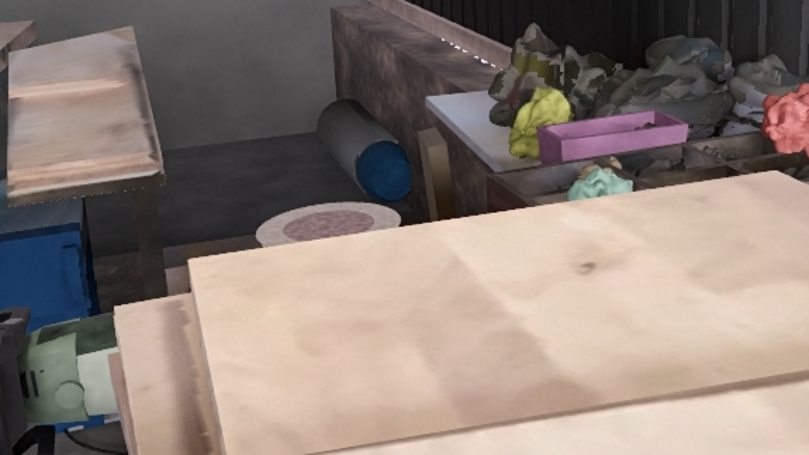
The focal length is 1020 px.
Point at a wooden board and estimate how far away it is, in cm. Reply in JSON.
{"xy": [73, 185], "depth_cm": 145.5}
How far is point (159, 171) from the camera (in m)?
1.503
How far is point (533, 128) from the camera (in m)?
1.746
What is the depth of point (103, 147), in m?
1.576
